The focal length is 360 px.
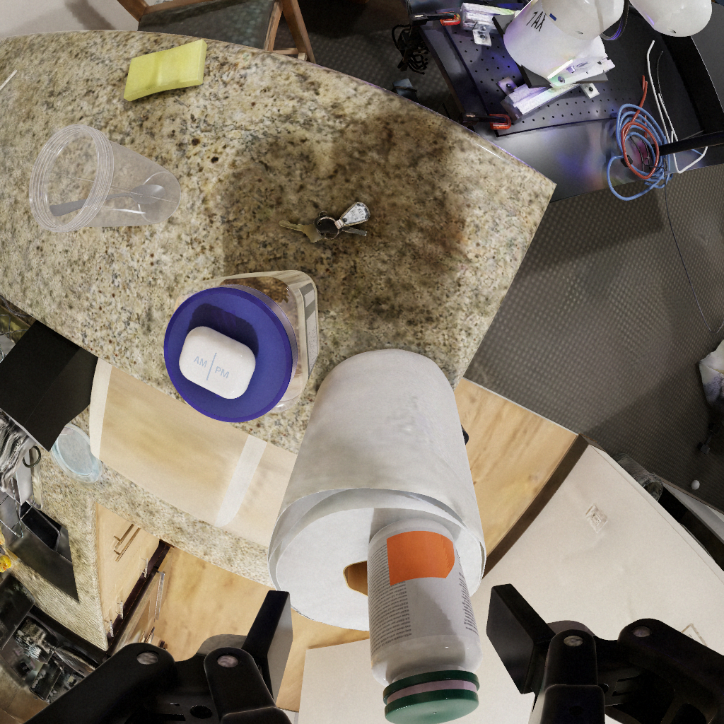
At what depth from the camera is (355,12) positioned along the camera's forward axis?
1.01m

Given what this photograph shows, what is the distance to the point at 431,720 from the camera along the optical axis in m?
0.10

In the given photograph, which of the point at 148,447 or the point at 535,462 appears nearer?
the point at 148,447

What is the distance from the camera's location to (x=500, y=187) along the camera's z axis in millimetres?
392

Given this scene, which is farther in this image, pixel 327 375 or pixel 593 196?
pixel 593 196

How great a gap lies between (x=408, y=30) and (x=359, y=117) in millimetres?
454

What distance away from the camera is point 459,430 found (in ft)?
1.09

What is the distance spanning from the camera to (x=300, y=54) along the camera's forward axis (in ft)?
2.92

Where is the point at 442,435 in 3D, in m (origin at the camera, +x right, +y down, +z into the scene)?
(0.061, 0.056, 0.268)

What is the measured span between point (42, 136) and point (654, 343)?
2303mm

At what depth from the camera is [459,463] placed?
0.849 ft

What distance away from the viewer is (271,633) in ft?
0.25

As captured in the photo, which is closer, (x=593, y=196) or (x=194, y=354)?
(x=194, y=354)

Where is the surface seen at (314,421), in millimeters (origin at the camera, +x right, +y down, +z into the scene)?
(-40, 50, 297)

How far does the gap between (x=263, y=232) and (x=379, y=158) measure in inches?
6.52

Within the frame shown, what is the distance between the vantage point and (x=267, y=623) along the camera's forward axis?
0.262 ft

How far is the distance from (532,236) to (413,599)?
17.05 inches

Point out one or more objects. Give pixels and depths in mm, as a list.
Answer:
- yellow sponge (155,75): 320 mm
- white paper towel roll (353,463): 206 mm
- clear tall plastic cup (93,177): 294 mm
- clear jar (294,295): 289 mm
- pill box (199,353): 250 mm
- keychain (336,225): 392 mm
